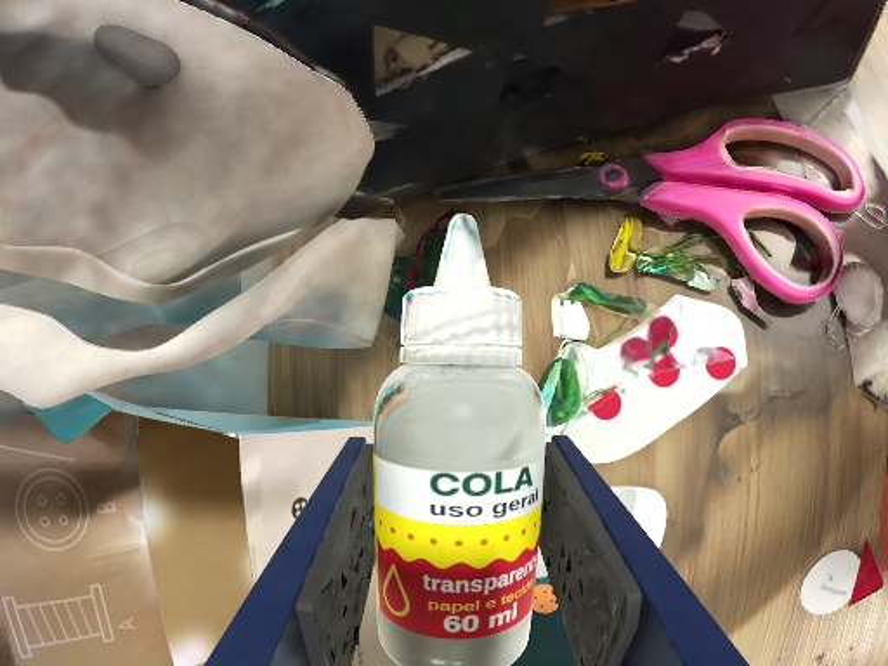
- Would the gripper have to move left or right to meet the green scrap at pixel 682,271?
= right
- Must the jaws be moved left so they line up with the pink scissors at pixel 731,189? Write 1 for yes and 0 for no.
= 0
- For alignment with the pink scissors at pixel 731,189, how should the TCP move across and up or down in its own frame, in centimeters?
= right 10.4, then up 8.3
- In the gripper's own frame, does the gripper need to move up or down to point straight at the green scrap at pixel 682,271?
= up
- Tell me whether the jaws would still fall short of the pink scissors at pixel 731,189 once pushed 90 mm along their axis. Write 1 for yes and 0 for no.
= 0
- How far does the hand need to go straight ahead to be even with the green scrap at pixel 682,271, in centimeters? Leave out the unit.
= 6.1
